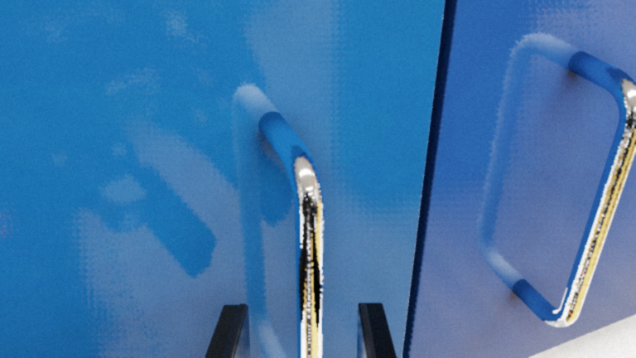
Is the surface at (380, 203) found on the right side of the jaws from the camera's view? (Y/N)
Y

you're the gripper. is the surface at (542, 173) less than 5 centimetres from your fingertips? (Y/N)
N

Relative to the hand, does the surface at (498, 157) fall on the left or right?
Right

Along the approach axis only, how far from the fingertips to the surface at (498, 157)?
About 4.4 centimetres

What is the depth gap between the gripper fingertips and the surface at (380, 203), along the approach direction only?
About 2.9 centimetres

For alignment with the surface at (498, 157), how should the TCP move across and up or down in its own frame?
Right by 6.7 centimetres, up by 4.5 centimetres

